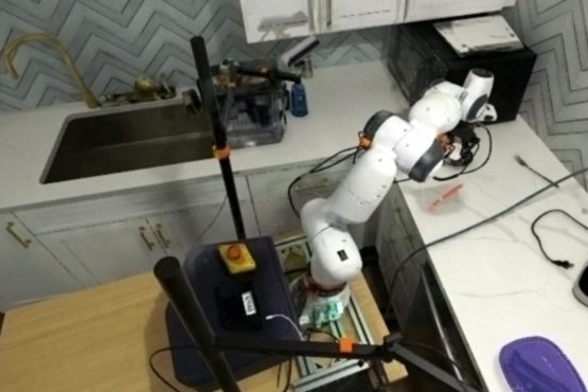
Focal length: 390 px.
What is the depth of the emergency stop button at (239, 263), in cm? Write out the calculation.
Physical size ≈ 11.1 cm
Endpoints: (230, 244), (246, 276)
Apparent size = √((246 − 230)² + (276 − 244)²) = 36 px
Distance from the camera = focal length × physical size ÷ apparent size = 390 × 11.1 ÷ 36 = 120.2 cm
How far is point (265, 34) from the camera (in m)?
1.518
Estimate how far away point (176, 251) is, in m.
1.898
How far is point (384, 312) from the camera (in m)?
2.042
